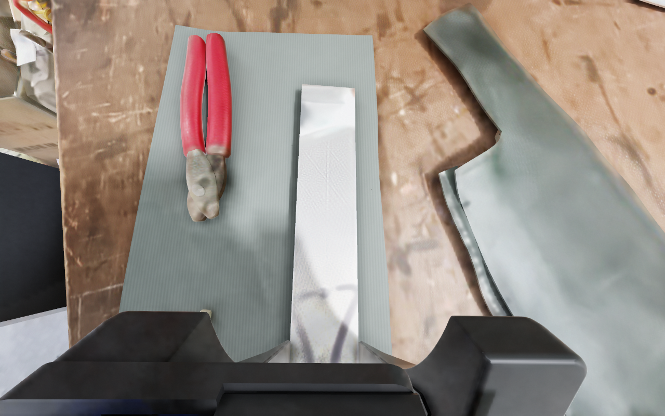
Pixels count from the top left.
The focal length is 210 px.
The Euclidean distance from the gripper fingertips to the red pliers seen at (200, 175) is 15.0 centimetres.
